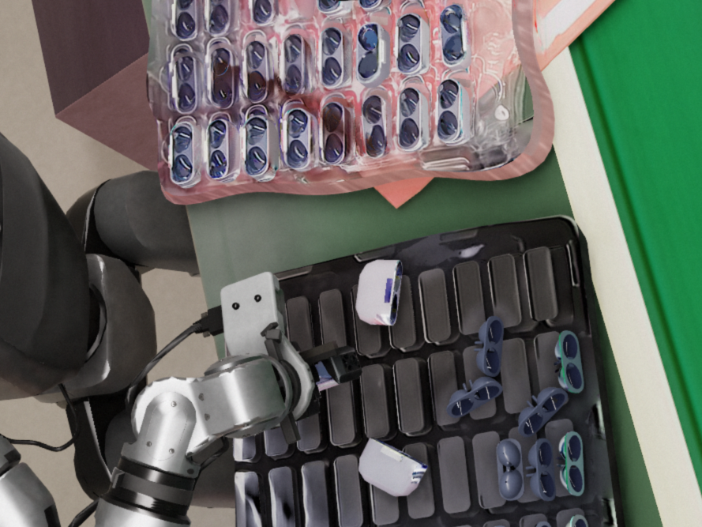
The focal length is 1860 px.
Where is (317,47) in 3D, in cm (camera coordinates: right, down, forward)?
(-3.1, -19.5, 167.4)

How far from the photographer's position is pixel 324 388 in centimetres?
156.8

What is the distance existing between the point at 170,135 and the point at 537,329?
39.6cm

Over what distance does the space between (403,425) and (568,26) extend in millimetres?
382

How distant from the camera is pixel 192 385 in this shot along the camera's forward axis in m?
1.37

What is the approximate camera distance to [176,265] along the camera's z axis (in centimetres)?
184.3

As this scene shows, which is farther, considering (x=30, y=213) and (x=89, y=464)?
(x=89, y=464)

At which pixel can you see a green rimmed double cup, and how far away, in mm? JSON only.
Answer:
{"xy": [572, 482], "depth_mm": 1485}

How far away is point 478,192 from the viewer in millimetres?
1637

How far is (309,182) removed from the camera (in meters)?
1.65

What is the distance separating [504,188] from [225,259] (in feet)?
0.90

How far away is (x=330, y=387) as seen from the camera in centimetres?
158.8

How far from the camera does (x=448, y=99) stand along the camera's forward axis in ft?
5.26

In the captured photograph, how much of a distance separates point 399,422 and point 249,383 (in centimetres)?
22.8

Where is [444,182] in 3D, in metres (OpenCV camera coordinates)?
(0.083, -0.072, 1.651)

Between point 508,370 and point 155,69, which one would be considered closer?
point 508,370

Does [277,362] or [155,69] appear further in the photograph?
[155,69]

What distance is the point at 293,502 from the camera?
158.1 centimetres
